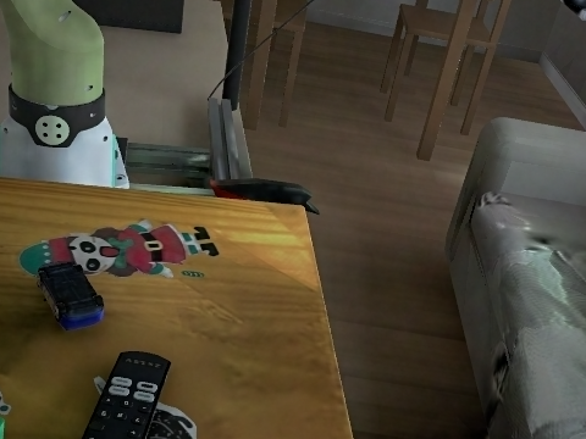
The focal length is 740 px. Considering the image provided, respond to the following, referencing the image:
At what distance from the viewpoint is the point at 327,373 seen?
54.7 centimetres

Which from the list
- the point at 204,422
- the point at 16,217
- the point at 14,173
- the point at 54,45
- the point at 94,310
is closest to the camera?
the point at 204,422

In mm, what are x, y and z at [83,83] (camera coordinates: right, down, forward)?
(-256, -166, 910)

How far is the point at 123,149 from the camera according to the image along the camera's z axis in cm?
112.5

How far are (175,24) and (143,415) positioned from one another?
4.555ft

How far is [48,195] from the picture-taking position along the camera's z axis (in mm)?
688

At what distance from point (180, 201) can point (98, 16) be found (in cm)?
111.6

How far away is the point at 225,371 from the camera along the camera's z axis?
532 millimetres

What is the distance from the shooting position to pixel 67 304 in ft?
1.74

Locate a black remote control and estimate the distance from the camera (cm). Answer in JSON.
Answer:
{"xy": [126, 411], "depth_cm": 46.6}

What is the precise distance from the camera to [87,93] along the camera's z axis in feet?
3.02

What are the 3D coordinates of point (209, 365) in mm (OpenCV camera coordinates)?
(-60, 105, 535)

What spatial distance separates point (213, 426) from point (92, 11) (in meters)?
1.39

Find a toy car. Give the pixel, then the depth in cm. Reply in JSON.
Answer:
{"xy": [60, 287], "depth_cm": 54.5}

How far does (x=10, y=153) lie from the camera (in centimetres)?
95.7

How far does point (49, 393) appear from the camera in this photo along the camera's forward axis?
48.8 cm

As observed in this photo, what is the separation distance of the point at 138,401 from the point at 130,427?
0.073ft

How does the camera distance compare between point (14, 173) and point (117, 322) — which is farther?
point (14, 173)
